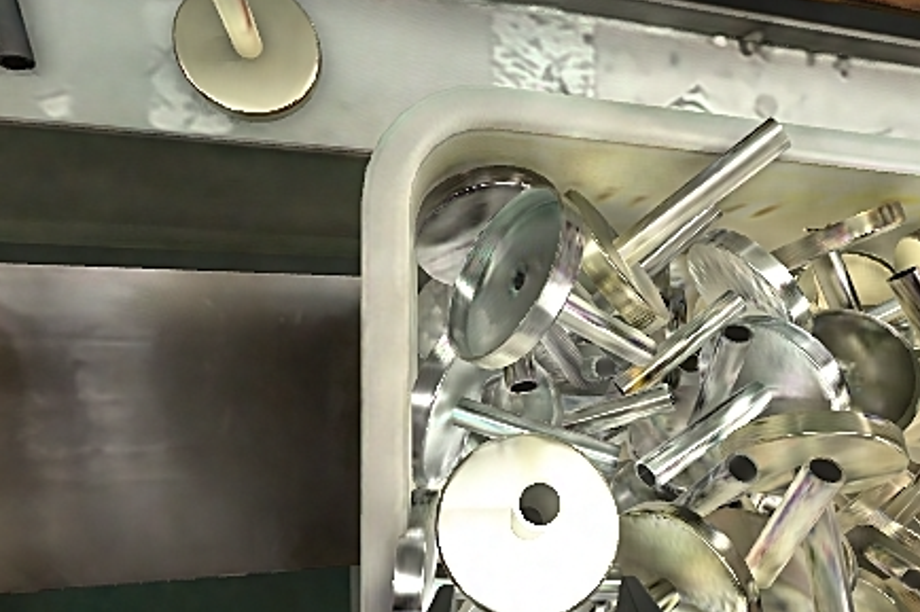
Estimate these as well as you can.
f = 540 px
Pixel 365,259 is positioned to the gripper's left.
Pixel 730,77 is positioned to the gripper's right.
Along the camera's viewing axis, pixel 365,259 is seventeen centimetres out.
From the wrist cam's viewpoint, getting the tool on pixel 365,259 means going up.
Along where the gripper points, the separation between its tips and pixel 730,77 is twenty-nine centimetres.
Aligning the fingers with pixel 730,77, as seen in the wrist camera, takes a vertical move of nine centimetres up.
